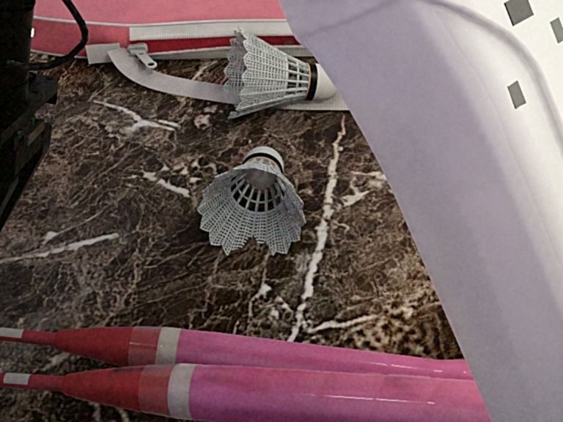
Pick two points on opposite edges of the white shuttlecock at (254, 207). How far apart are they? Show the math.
Real size ≈ 5.9 cm
Endpoints: (209, 231), (294, 188)
Size in the image = √((294 - 209)² + (231 - 188)²) = 95 px
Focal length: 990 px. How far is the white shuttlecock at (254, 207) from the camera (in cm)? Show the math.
Depth = focal length × real size / size in the image = 990 × 5.9 / 95 = 61.5 cm
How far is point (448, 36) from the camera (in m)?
0.20
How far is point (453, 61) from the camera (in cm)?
20.6
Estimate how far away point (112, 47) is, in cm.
73.3
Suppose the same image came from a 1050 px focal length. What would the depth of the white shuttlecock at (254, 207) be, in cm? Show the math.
Depth = focal length × real size / size in the image = 1050 × 5.9 / 95 = 65.2 cm
